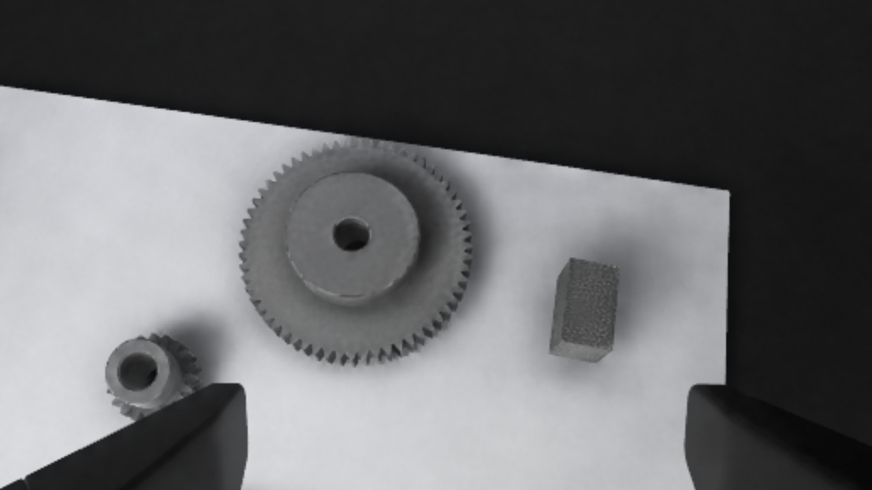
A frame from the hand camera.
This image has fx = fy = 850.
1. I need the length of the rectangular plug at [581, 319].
0.025 m.
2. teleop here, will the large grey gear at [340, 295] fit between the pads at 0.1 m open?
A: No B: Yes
B
